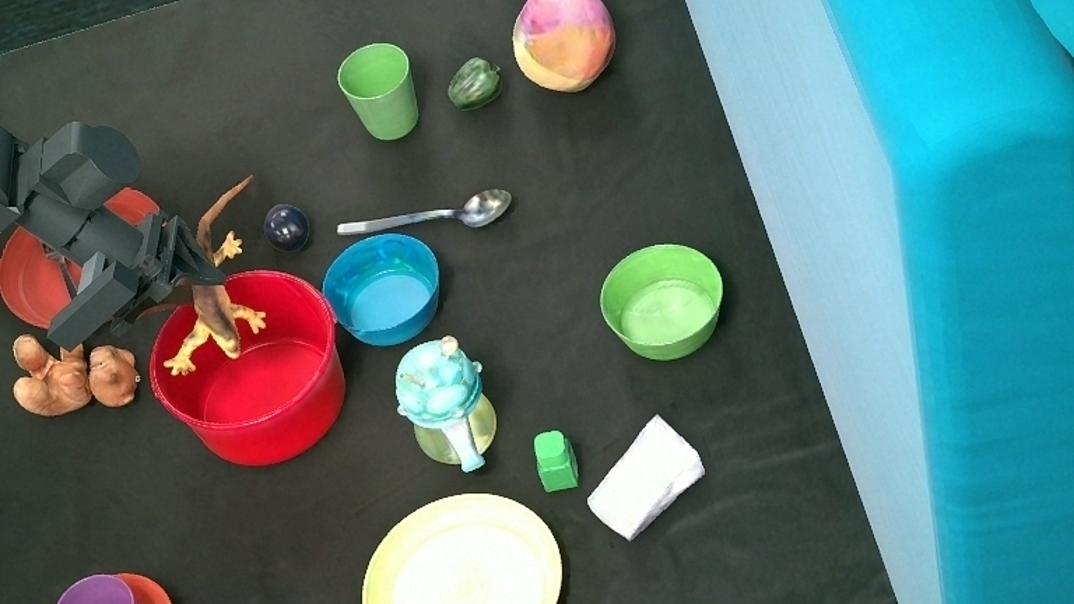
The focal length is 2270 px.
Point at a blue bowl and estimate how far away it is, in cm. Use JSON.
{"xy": [402, 278], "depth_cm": 225.9}
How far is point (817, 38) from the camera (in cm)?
109.3
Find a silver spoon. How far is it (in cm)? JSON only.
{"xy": [499, 199], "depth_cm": 228.2}
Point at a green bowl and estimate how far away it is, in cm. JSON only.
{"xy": [660, 288], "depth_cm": 218.6}
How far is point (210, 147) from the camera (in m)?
2.421
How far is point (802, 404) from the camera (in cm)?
208.0
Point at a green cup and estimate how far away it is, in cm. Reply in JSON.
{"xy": [388, 112], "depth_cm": 232.3}
